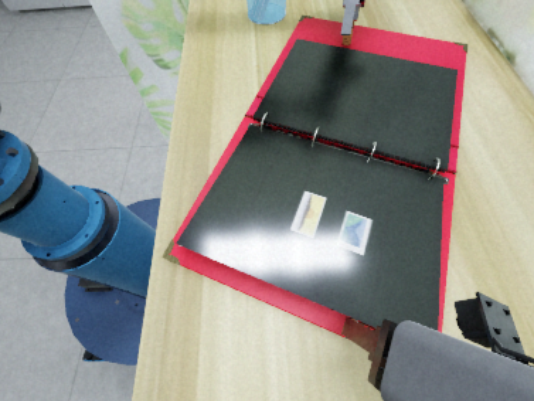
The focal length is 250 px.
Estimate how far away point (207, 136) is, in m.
0.40
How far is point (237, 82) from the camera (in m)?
0.46
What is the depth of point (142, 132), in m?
1.41
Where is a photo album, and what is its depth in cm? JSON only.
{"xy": [334, 228], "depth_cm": 29.6}
